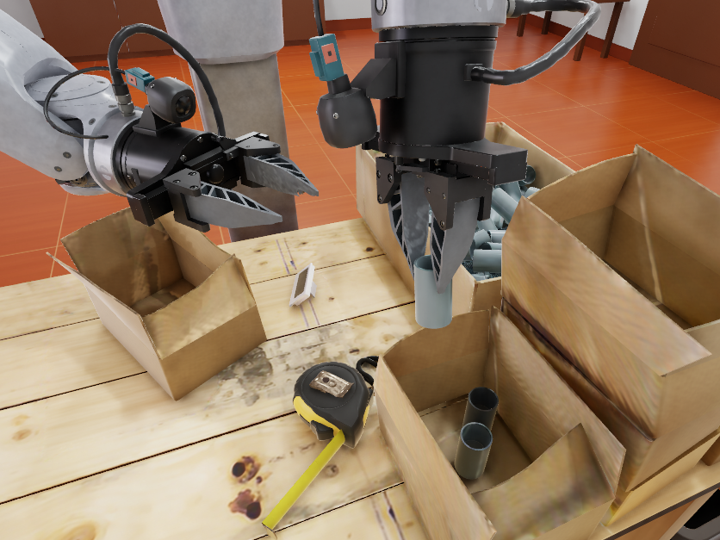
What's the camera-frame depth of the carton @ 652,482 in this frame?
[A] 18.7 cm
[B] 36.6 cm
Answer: [B]
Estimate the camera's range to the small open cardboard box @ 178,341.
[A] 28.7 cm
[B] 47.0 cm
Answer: [B]
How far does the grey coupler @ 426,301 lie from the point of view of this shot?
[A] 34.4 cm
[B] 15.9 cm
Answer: [A]
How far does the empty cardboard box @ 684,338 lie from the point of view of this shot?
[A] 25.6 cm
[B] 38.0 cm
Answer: [A]
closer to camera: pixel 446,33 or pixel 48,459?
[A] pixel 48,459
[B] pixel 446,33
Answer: [B]
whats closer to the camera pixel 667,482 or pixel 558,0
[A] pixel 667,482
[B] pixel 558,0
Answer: [B]
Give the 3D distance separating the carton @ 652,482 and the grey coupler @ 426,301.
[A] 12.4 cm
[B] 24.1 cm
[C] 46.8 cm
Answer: [B]
